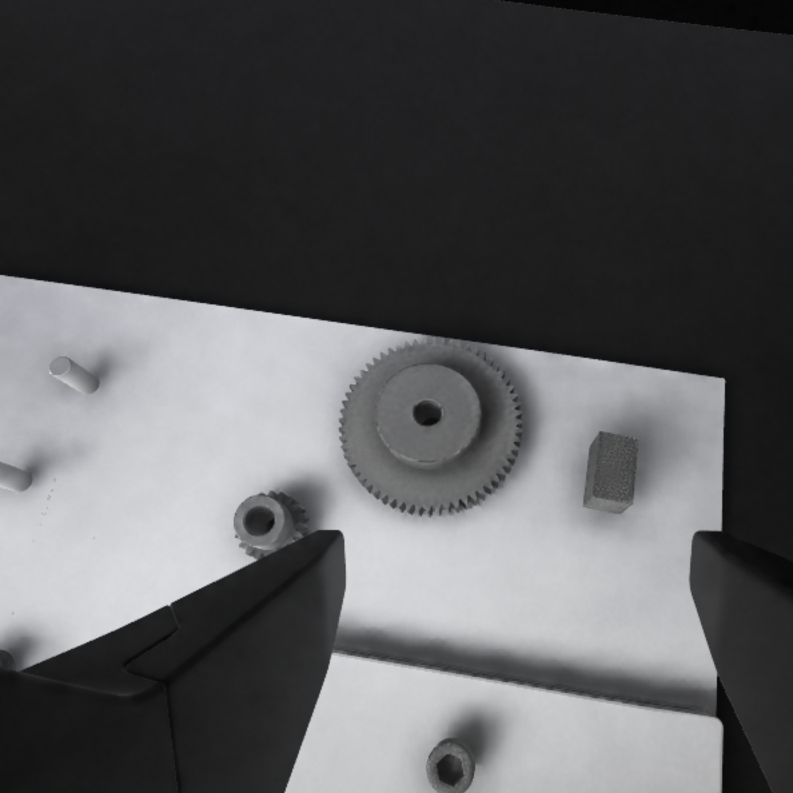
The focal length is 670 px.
Operator: how much the gripper must go left-right, up-down and front-back for touching the small grey fastener @ (458, 761)?
a. 12 millimetres left, 87 millimetres down, 52 millimetres forward b. 12 millimetres left, 87 millimetres up, 52 millimetres forward
Robot: a.
Operator: How far away is the large grey gear @ (418, 461) from the hand's fingertips?
a. 172 millimetres b. 106 millimetres
Robot: b.
Operator: Is the small grey gear @ (289, 529) left or right of the gripper, and by how much?
a. 67 millimetres left b. 67 millimetres right
Robot: a.
Operator: Which is nearer to the fingertips of the gripper, the rectangular plug @ (608, 479) or pixel (665, 596)?
a. the rectangular plug @ (608, 479) b. pixel (665, 596)
Robot: a.
Operator: fingers to pixel (485, 544) how far
a. 117 millimetres b. 170 millimetres
Robot: a.
Operator: What is the forward (approach-axis) distance from the jaw tips to the small grey gear @ (289, 529)?
a. 168 millimetres b. 94 millimetres
Robot: b.
